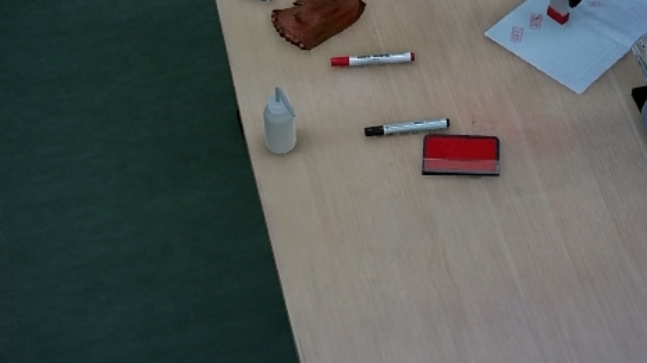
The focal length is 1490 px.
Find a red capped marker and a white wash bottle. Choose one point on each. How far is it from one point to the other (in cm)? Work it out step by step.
Red capped marker: at (408, 57), depth ≈ 265.2 cm
White wash bottle: at (285, 136), depth ≈ 249.2 cm
Difference across the image ≈ 25.1 cm
Depth difference = 265.2 − 249.2 = 16.0 cm
Distance = √(difference across the image² + depth difference²) = √(25.1² + 16.0²) = 29.8 cm
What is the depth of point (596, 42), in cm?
268.9
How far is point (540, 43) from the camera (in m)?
2.687
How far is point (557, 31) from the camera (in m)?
2.708
